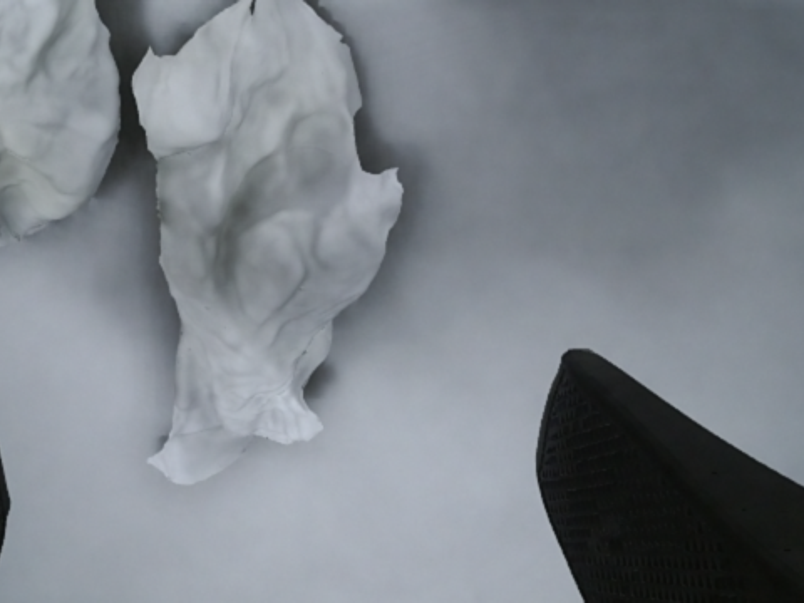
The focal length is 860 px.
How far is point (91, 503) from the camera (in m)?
0.191
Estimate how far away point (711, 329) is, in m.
0.185
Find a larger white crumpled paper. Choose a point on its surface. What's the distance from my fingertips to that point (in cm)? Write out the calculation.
Where the fingertips would meet: at (278, 421), depth ≈ 12.3 cm
Larger white crumpled paper: at (250, 220), depth ≈ 14.9 cm
Forward = object depth - fingertip depth = 14.9 - 12.3 = 2.6 cm
Right of the fingertips ≈ -0.7 cm
Down from the fingertips ≈ -3.1 cm
Straight-line distance = √(forward² + right² + down²) = √(2.6² + (-0.7)² + (-3.1)²) = 4.1 cm
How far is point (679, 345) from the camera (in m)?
0.186
